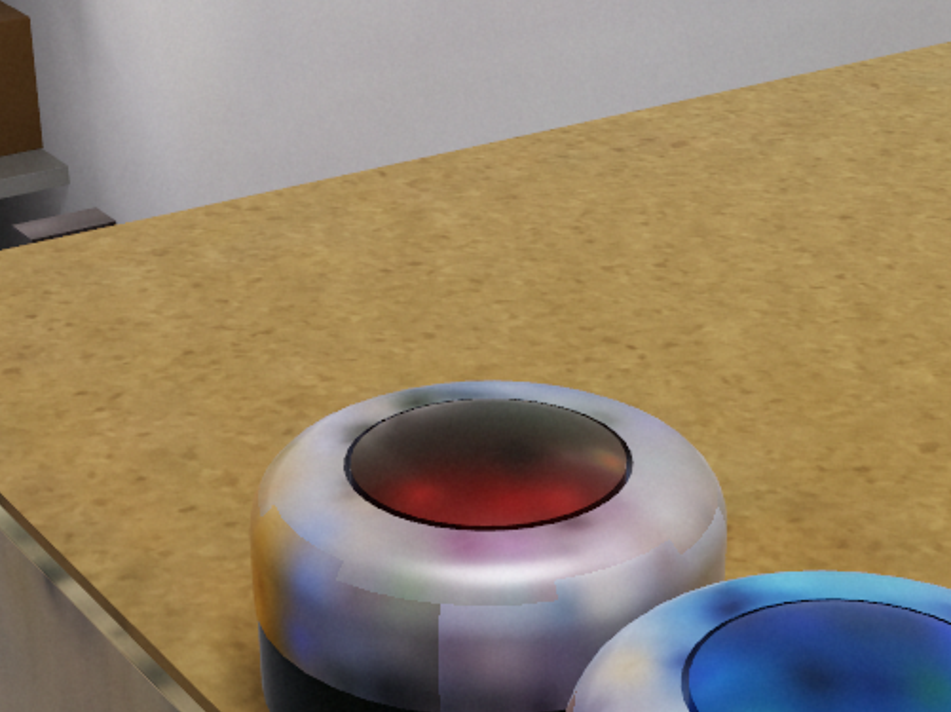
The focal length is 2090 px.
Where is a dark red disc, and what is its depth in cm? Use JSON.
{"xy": [496, 445], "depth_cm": 30.9}
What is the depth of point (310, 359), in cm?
43.7
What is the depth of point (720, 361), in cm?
43.7
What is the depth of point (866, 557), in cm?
36.2
